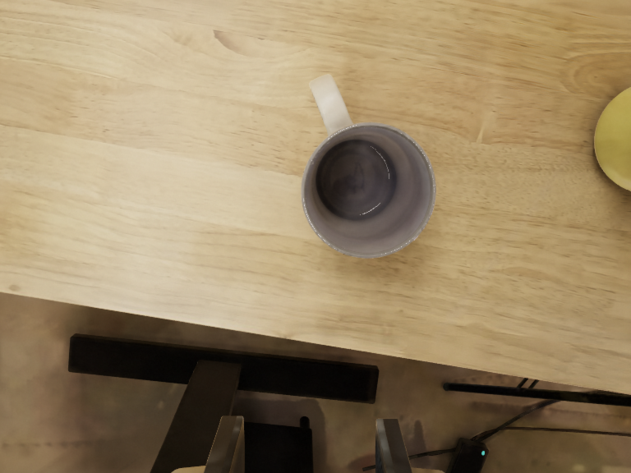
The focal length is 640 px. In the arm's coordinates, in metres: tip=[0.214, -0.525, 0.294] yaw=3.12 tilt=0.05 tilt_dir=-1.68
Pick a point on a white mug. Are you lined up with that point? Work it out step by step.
White mug: pixel (361, 194)
Where the gripper would land: (311, 255)
Gap right in the image ~ 0.040 m
Gap up in the image ~ 0.052 m
Image right, in the arm's axes = (cos(yaw), sin(yaw)) = (cos(3.12), sin(3.12)) = (-1.000, 0.022)
Image up, in the arm's axes = (-sin(yaw), cos(yaw)) = (-0.022, -1.000)
Move = gap right * image right + gap up * image up = 0.040 * (-1.000, 0.022) + 0.052 * (-0.022, -1.000) = (-0.041, -0.051) m
New position = tip + move = (0.214, -0.525) + (-0.041, -0.051) = (0.173, -0.576) m
Distance to move = sqrt((-0.041)**2 + (-0.051)**2) = 0.065 m
Lined up (within 0.02 m)? 0.065 >= 0.02, so no
